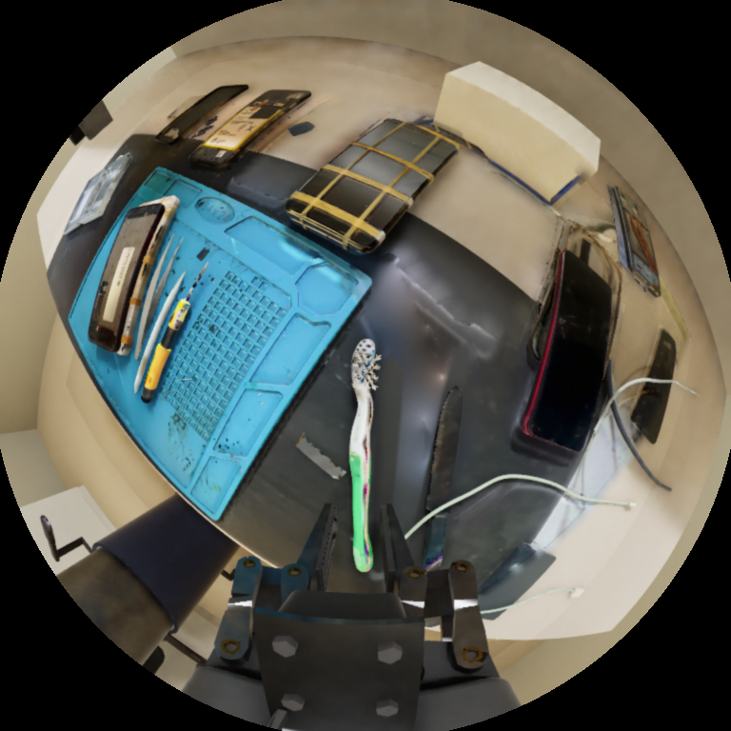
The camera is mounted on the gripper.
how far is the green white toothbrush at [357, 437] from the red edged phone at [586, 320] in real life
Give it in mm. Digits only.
212
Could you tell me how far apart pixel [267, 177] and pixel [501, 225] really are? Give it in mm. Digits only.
214
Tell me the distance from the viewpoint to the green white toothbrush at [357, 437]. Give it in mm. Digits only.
162
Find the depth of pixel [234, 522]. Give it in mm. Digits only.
172
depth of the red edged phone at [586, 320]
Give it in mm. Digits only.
162
